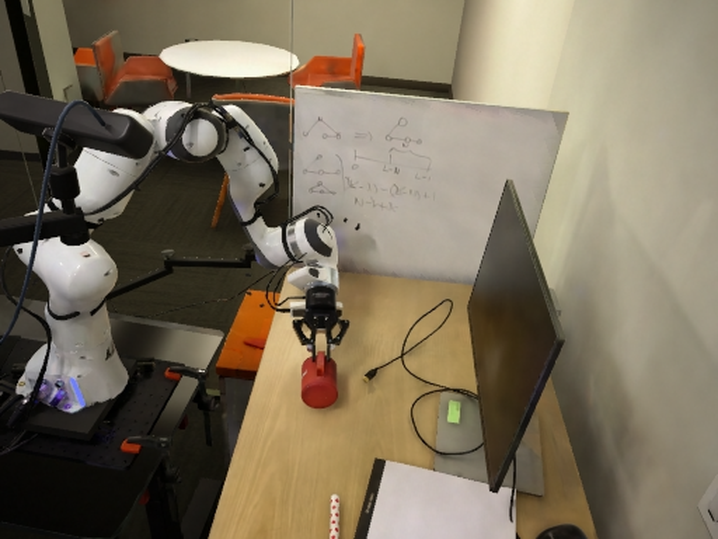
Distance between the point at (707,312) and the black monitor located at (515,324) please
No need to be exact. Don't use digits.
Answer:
one foot
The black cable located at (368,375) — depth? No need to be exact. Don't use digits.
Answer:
five feet
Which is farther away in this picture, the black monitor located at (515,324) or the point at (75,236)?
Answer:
the black monitor located at (515,324)
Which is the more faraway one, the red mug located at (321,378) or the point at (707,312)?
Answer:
the red mug located at (321,378)
